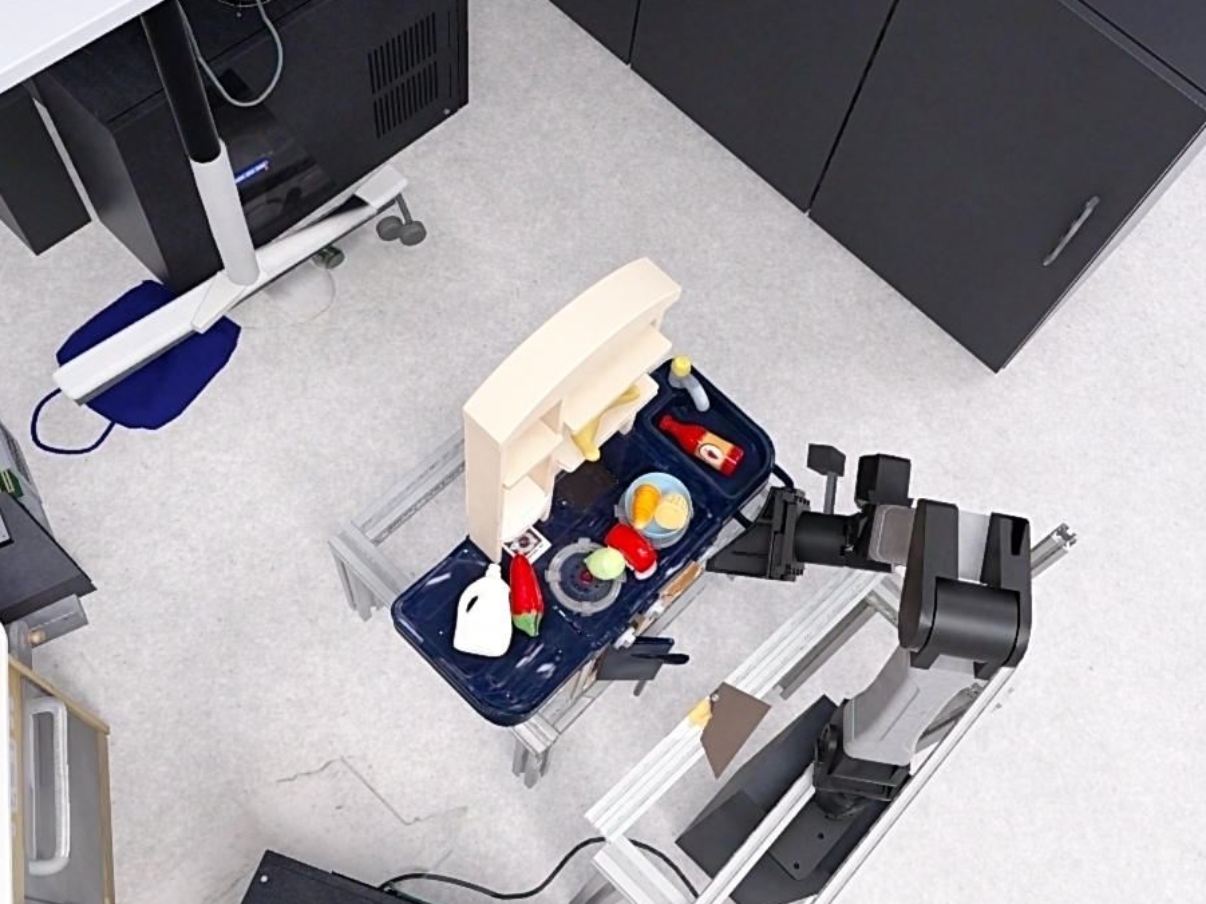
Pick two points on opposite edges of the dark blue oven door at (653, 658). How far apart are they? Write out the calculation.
Real size ≈ 10.0 cm
Edge pixels: (601, 658), (689, 658)
Size in pixels = 689 - 601 = 88 px
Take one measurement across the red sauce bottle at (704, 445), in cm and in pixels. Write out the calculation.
Real size ≈ 10.0 cm
Edge pixels: (661, 421), (737, 464)
Size in pixels = √((737 - 661)² + (464 - 421)²) = 87 px
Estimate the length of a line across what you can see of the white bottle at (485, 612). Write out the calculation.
Real size ≈ 9.5 cm
Edge pixels: (480, 654), (491, 563)
Size in pixels = √((491 - 480)² + (654 - 563)²) = 92 px
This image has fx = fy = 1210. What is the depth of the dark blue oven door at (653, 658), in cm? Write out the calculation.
Depth = focal length · real size / size in pixels = 1210 · 10.0 / 88 = 137.5 cm
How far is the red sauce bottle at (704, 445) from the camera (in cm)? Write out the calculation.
Depth = focal length · real size / size in pixels = 1210 · 10.0 / 87 = 139.1 cm
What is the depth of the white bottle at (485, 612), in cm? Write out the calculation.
Depth = focal length · real size / size in pixels = 1210 · 9.5 / 92 = 124.9 cm
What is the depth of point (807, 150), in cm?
200.9
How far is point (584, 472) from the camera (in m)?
1.346
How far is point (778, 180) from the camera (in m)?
2.116
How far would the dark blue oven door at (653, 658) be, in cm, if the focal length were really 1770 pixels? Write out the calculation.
Depth = focal length · real size / size in pixels = 1770 · 10.0 / 88 = 201.1 cm
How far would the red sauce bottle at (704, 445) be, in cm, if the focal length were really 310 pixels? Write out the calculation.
Depth = focal length · real size / size in pixels = 310 · 10.0 / 87 = 35.6 cm
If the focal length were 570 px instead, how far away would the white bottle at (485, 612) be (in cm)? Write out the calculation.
Depth = focal length · real size / size in pixels = 570 · 9.5 / 92 = 58.9 cm
